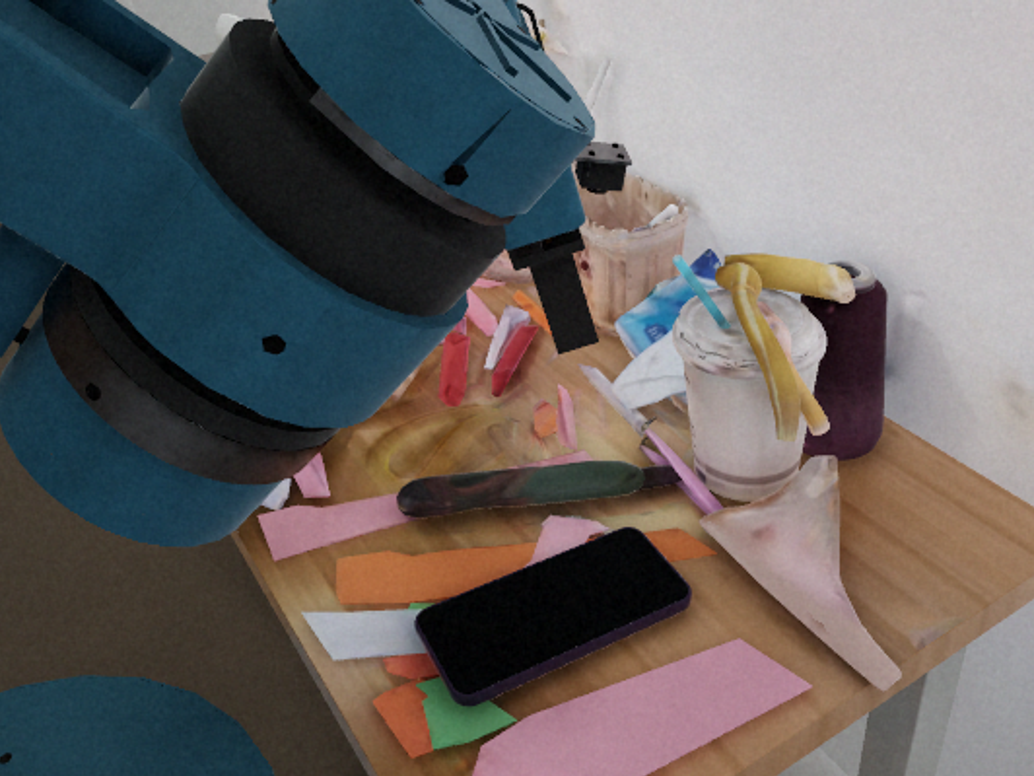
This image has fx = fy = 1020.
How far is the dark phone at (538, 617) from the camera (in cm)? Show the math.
True size: about 14.8 cm
Endpoints: (433, 664), (668, 560)
Size in the image = sqrt((668 - 433)^2 + (664 - 560)^2) = 257 px
Depth = focal length * true size / size in the image = 1020 * 14.8 / 257 = 58.7 cm
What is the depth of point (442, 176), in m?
0.208
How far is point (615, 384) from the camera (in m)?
0.752
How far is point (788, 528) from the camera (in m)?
0.582
